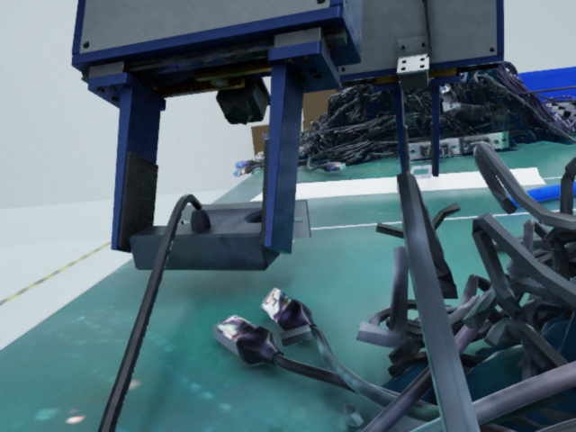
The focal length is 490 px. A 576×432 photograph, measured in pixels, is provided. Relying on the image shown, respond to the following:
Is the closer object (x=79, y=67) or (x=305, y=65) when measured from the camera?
(x=305, y=65)

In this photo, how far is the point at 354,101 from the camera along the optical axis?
0.778 meters

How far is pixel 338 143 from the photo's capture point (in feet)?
2.519

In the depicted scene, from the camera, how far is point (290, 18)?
0.225 meters

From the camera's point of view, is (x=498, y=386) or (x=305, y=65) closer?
(x=498, y=386)

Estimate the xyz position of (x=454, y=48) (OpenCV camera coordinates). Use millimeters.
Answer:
(150, -151, 438)

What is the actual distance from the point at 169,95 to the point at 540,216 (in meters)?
0.224

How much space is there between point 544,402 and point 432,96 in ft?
1.342

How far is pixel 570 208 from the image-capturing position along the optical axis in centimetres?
14.3

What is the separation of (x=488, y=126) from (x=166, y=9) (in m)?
0.564

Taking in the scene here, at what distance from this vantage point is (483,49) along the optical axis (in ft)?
1.417

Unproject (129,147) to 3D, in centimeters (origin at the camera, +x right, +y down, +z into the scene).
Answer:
(-8.4, -3.6, 25.6)

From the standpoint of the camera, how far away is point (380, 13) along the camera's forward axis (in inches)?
17.70

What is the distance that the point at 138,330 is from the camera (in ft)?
0.447

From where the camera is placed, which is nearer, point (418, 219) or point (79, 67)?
point (418, 219)

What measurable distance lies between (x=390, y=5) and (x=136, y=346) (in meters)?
0.410

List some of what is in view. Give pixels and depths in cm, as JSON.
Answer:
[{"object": "black cable", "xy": [121, 383], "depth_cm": 12.3}, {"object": "white sheet", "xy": [364, 185], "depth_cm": 52.0}]

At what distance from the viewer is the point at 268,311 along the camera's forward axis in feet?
0.686
